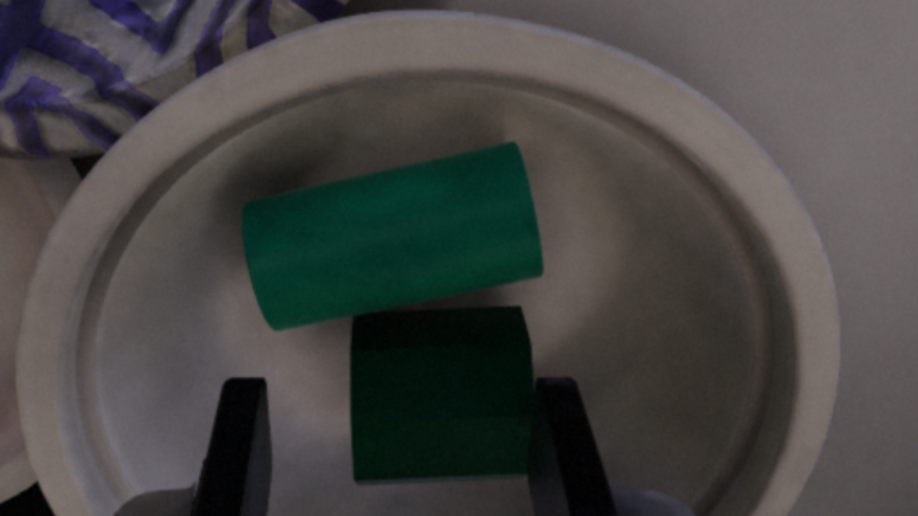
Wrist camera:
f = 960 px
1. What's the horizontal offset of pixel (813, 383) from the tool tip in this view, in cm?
right 7.8cm
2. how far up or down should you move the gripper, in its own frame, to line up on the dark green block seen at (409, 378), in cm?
down 1.5cm
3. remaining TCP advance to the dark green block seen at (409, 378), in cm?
3.2cm
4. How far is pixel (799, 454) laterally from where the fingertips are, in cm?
right 7.9cm
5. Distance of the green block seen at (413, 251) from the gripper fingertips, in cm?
3.7cm
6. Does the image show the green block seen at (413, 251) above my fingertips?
yes
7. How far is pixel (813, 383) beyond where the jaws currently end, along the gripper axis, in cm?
1.1cm
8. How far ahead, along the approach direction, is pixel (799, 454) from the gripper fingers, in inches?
0.4in
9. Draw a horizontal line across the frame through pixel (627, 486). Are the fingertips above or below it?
above
